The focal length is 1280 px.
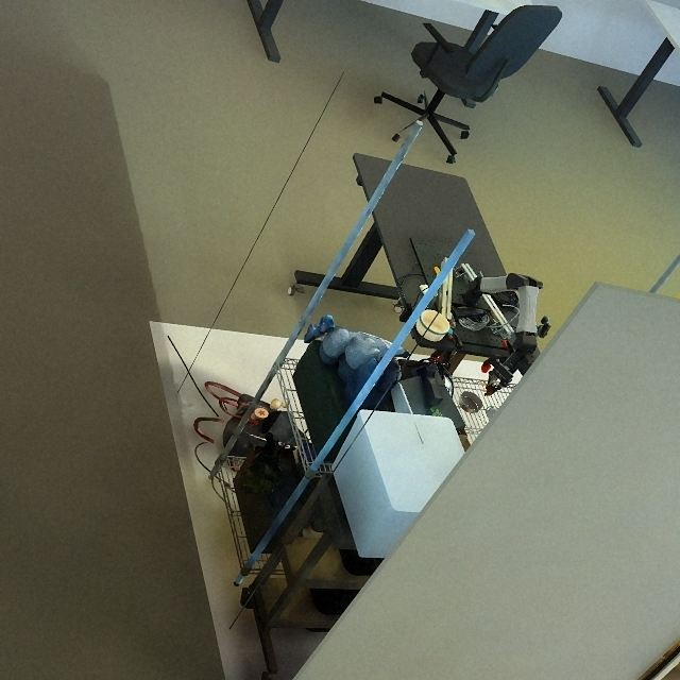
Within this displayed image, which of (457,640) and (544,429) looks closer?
(544,429)

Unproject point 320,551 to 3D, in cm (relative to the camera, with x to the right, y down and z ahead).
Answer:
(-6.6, 70.7, 428.2)

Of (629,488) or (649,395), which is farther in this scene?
(629,488)

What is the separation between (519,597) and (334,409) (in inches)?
34.16

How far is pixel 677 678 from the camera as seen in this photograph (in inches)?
195.46

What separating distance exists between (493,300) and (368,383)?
152.6cm

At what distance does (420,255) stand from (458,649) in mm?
1850

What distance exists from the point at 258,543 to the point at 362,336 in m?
0.884

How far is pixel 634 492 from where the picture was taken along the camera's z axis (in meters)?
3.736

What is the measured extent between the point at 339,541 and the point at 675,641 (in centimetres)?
129.9

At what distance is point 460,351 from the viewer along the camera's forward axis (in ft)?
16.684

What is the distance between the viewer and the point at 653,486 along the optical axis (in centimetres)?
373.2

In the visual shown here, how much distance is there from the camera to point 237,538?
4.804 m

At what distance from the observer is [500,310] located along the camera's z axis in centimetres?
544.4

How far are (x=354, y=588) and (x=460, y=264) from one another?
64.21 inches

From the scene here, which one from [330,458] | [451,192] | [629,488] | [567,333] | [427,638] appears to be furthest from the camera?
[451,192]

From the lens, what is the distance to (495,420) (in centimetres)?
333.6

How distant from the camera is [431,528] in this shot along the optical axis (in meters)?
3.650

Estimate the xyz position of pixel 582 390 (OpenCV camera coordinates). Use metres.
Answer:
(0.627, 0.130, 3.319)

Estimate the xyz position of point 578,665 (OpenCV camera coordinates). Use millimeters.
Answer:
(835, 1140, 4495)

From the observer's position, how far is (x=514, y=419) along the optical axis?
3.348 meters

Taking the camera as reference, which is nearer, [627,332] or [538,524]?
[627,332]

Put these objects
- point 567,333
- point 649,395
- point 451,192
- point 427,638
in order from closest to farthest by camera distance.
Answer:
point 567,333 < point 649,395 < point 427,638 < point 451,192
